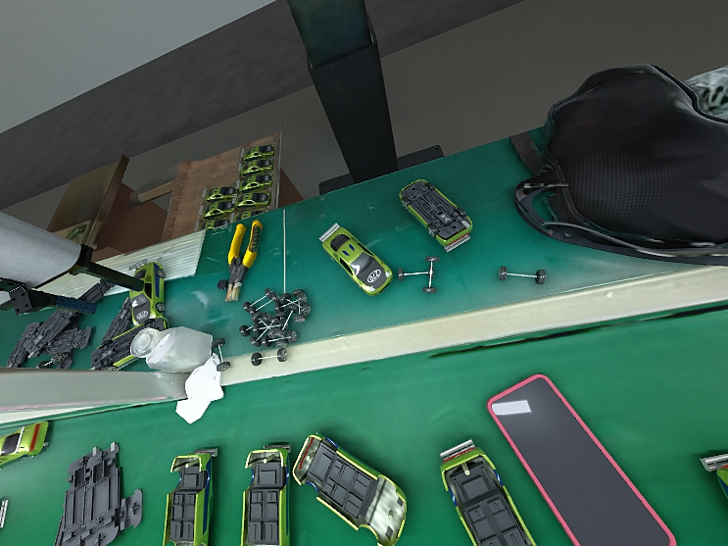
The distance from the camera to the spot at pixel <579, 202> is 35 cm.
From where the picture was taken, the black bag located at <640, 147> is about 32 cm away.
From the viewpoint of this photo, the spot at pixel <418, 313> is 37 cm away.
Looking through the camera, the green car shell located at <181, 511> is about 33 cm away.
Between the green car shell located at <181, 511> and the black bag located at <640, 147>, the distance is 76 cm.
